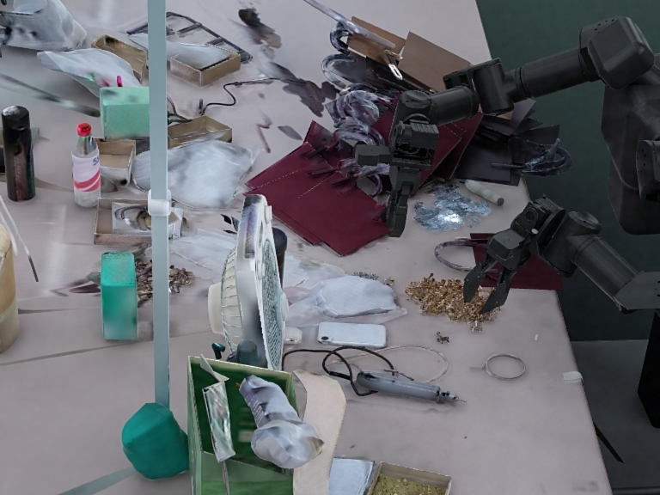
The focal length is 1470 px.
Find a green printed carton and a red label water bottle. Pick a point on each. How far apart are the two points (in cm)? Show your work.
Green printed carton: at (236, 431), depth ≈ 279.4 cm
Red label water bottle: at (85, 165), depth ≈ 348.2 cm
Difference in the image plane ≈ 67.6 cm
Depth difference = 348.2 - 279.4 = 68.8 cm
Distance = √(difference in the image plane² + depth difference²) = √(67.6² + 68.8²) = 96.5 cm
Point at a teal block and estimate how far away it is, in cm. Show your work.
Pixel: (120, 267)
Edges: (117, 251), (120, 340)
Size in pixels = √((120 - 117)² + (340 - 251)²) = 89 px
True size ≈ 18.8 cm
Depth = focal length × true size / size in pixels = 1470 × 18.8 / 89 = 310.5 cm
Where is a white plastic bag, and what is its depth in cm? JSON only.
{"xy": [205, 174], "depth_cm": 365.3}
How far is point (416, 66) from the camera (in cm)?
390.0
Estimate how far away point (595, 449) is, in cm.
292.3
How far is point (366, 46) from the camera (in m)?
4.00
